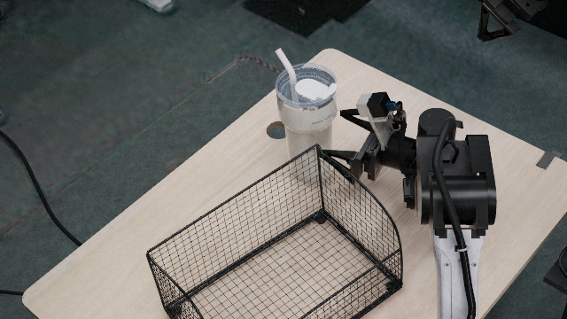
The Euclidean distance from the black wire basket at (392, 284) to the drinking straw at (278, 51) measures 0.42 metres.
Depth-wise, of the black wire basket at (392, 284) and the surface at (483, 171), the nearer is the surface at (483, 171).
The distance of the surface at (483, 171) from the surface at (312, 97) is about 0.38 metres.
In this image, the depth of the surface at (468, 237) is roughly 0.99 metres.
